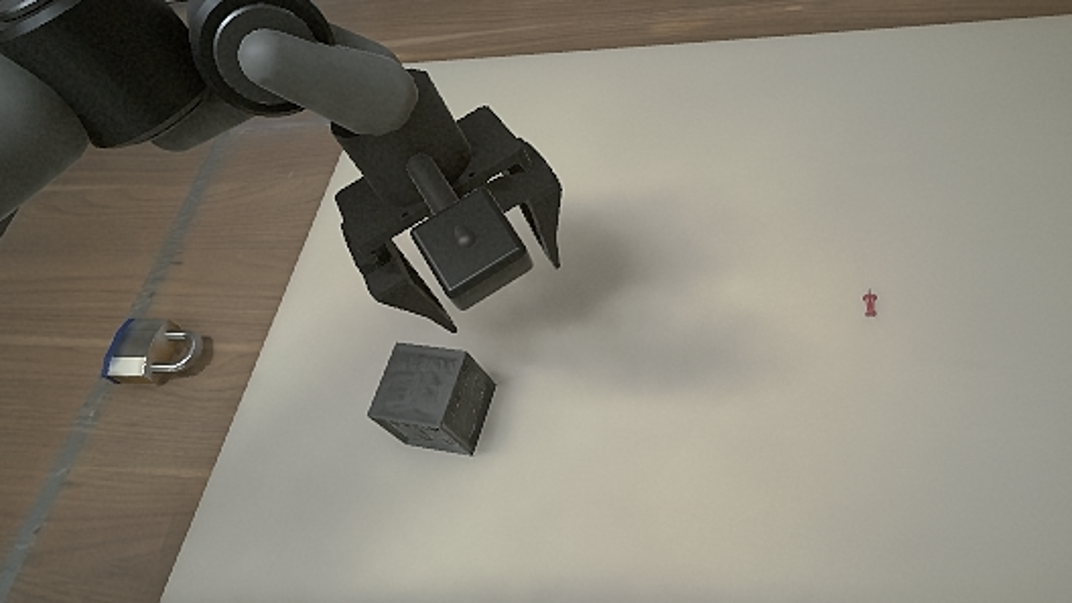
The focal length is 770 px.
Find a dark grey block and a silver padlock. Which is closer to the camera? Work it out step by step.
Dark grey block: at (453, 386), depth ≈ 48.2 cm
Silver padlock: at (143, 354), depth ≈ 61.4 cm
Compare the depths: 48.2 < 61.4
Closer: dark grey block
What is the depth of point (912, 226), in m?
0.519
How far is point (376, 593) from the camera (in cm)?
48.6
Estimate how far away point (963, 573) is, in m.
0.413
